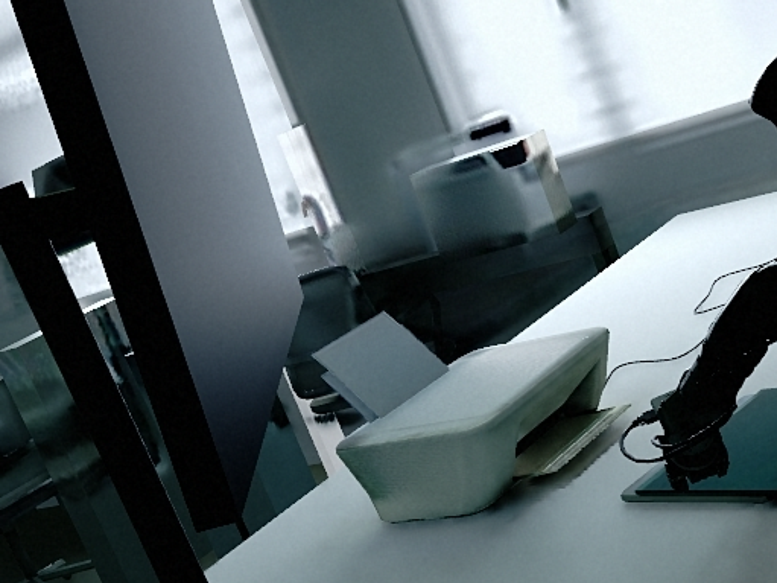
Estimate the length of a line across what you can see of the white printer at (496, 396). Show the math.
Actual size ≈ 44.6 cm
Opposite edges: (354, 431), (606, 369)
Size in pixels = √((606 - 354)² + (431 - 369)²) = 260 px
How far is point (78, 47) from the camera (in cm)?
75.1
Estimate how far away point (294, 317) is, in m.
1.29
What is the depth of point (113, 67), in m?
0.82
